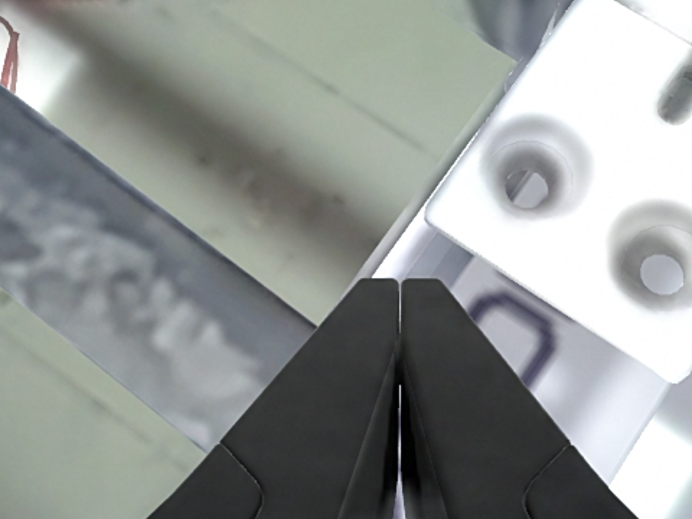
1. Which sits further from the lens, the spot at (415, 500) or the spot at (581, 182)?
the spot at (581, 182)
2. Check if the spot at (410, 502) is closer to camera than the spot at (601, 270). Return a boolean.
true
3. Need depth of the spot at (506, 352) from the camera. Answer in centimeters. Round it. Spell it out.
eighteen centimetres
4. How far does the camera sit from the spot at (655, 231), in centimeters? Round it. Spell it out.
fourteen centimetres
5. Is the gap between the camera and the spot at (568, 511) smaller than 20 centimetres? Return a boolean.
true
